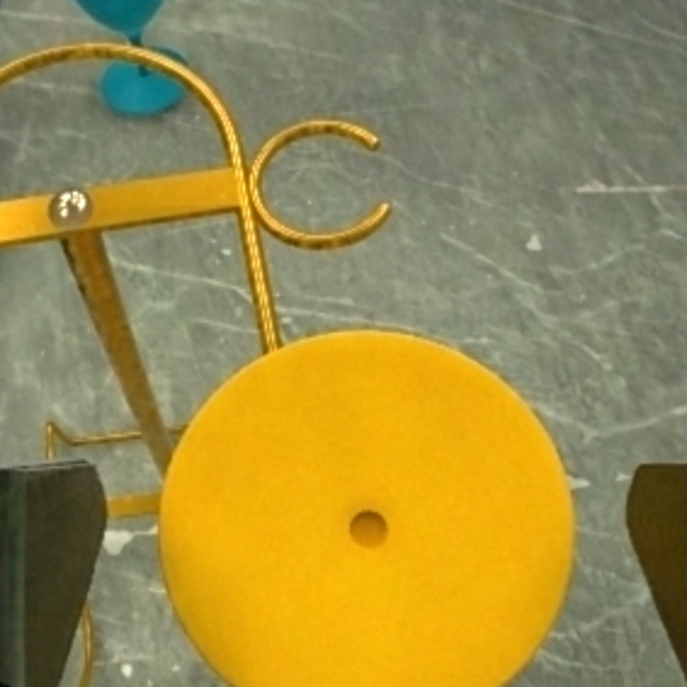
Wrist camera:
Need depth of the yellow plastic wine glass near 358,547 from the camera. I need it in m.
Looks like 0.141 m.
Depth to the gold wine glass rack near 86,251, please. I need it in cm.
Somewhere near 17.3 cm.
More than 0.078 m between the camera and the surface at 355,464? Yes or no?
yes
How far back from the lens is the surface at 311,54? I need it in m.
The camera is 0.625 m from the surface at 311,54.
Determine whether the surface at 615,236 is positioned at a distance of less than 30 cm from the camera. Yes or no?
no
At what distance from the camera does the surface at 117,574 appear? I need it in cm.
Roughly 45.0 cm.
